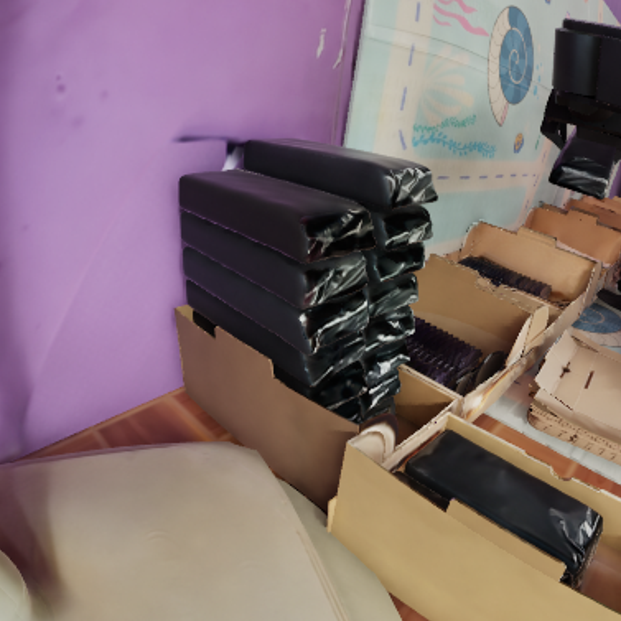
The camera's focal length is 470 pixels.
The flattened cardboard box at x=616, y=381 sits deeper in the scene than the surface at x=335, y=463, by 15.4 cm.
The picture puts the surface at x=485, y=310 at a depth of 58.6 cm.
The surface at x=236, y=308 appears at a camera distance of 41.1 cm.
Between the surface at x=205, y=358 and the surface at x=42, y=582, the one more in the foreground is the surface at x=42, y=582.
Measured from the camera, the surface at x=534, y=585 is 21.7 cm away.
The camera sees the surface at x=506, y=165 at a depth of 87.9 cm.
